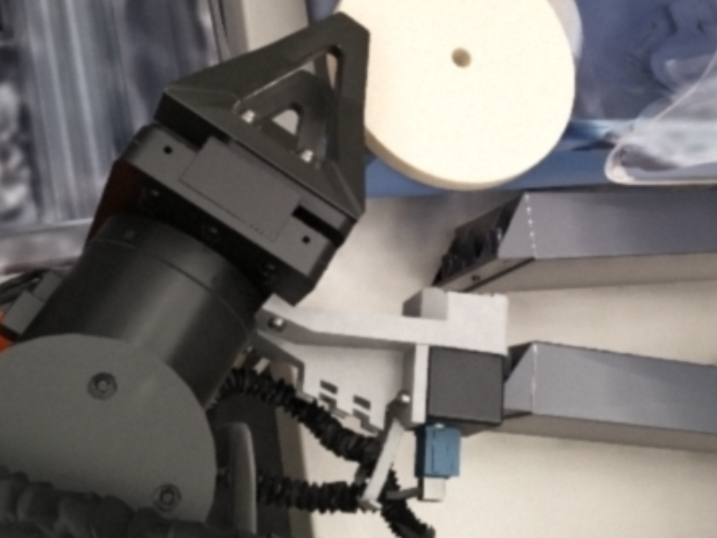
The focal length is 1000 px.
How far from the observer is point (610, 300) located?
51.0 cm

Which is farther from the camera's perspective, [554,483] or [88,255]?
[554,483]

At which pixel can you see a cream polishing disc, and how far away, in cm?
(463, 115), 37.5 cm

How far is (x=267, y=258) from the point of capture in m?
0.29

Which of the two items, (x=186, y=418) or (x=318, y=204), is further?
(x=318, y=204)

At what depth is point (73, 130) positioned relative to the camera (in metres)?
0.55

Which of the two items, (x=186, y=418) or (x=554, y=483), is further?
(x=554, y=483)

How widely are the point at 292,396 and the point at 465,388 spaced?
0.203 ft

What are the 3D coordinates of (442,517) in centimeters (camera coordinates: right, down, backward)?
(3.9, 11.2, -46.3)

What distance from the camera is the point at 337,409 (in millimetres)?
331

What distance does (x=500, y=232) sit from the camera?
41.8 cm

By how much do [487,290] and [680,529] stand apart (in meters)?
0.16

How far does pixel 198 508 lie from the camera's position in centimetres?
21.7

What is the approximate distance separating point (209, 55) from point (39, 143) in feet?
0.45

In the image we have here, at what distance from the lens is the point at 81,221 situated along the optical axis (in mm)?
439

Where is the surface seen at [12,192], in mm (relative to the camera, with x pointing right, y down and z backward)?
(-186, -43, -577)

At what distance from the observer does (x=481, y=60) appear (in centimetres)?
38.2

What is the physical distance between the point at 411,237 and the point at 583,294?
9.6cm
